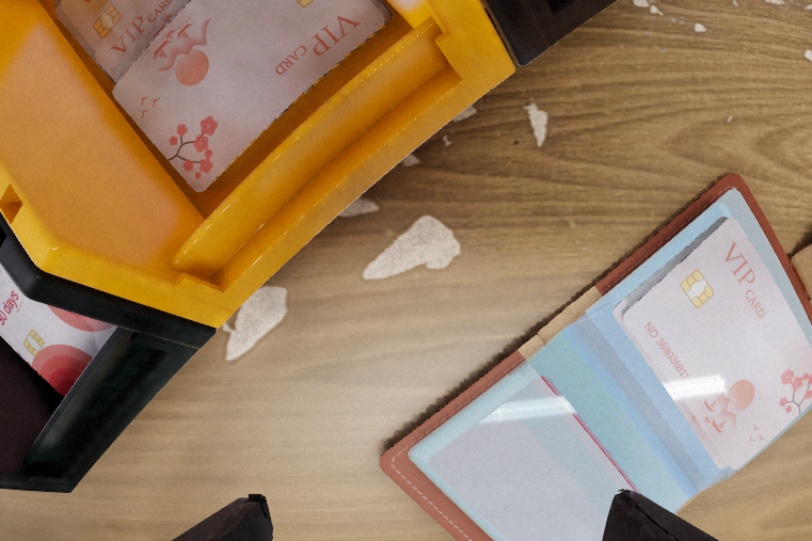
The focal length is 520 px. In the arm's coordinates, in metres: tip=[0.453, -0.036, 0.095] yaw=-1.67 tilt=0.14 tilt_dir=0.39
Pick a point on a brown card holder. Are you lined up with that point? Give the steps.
Brown card holder: at (500, 459)
Going straight down, the gripper lands at: (451, 358)
Error right in the picture ≈ 0.017 m
Error up in the picture ≈ -0.034 m
Picture right, in the arm's axes = (cos(yaw), sin(yaw)) = (cos(-1.67), sin(-1.67)) = (-0.099, -0.995)
Picture up, in the arm's axes = (-sin(yaw), cos(yaw)) = (0.995, -0.099)
Move = error right · picture right + error up · picture up = 0.017 · (-0.099, -0.995) + (-0.034) · (0.995, -0.099) = (-0.036, -0.014) m
New position = tip + move = (0.453, -0.036) + (-0.036, -0.014) = (0.417, -0.050) m
Distance to move = √((-0.036)² + (-0.014)²) = 0.039 m
Lined up (within 0.02 m)? 0.039 ≥ 0.02, so no
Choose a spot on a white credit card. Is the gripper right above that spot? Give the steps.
White credit card: at (200, 102)
Going straight down, the gripper lands at: (451, 358)
Error right in the picture ≈ -0.082 m
Error up in the picture ≈ 0.094 m
Picture right, in the arm's axes = (cos(yaw), sin(yaw)) = (cos(-1.67), sin(-1.67)) = (-0.099, -0.995)
Picture up, in the arm's axes = (-sin(yaw), cos(yaw)) = (0.995, -0.099)
Move = error right · picture right + error up · picture up = -0.082 · (-0.099, -0.995) + 0.094 · (0.995, -0.099) = (0.102, 0.072) m
New position = tip + move = (0.453, -0.036) + (0.102, 0.072) = (0.555, 0.036) m
Distance to move = √(0.102² + 0.072²) = 0.125 m
Lined up (within 0.02 m)? 0.125 ≥ 0.02, so no
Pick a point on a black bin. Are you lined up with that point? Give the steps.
Black bin: at (6, 404)
Going straight down, the gripper lands at: (451, 358)
Error right in the picture ≈ -0.190 m
Error up in the picture ≈ -0.012 m
Picture right, in the arm's axes = (cos(yaw), sin(yaw)) = (cos(-1.67), sin(-1.67)) = (-0.099, -0.995)
Picture up, in the arm's axes = (-sin(yaw), cos(yaw)) = (0.995, -0.099)
Move = error right · picture right + error up · picture up = -0.190 · (-0.099, -0.995) + (-0.012) · (0.995, -0.099) = (0.007, 0.190) m
New position = tip + move = (0.453, -0.036) + (0.007, 0.190) = (0.460, 0.154) m
Distance to move = √(0.007² + 0.190²) = 0.190 m
Lined up (within 0.02 m)? 0.190 ≥ 0.02, so no
